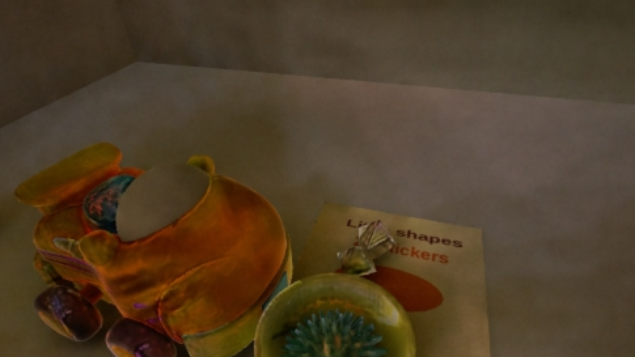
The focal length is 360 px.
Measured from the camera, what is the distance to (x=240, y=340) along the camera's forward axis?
152mm

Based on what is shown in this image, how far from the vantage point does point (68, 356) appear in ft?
0.53

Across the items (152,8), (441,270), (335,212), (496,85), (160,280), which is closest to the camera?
(160,280)

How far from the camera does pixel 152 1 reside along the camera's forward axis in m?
0.46

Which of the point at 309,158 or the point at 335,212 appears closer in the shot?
the point at 335,212

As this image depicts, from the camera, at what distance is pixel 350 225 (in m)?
0.23

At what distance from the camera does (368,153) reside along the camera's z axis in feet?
1.00

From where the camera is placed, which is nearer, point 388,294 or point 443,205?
point 388,294

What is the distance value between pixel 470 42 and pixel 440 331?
1.096 ft

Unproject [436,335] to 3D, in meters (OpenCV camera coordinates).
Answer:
(0.057, 0.075, 0.163)

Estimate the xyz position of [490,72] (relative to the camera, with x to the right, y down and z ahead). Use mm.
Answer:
(195, -117, 404)

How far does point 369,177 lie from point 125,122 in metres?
0.25

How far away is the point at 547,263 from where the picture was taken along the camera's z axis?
201 millimetres

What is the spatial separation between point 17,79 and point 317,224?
1.128ft

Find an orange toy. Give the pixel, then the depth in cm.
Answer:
(186, 289), 13.4 cm

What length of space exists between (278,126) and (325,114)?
52mm

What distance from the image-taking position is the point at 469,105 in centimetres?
38.5

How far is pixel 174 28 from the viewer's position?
1.557ft
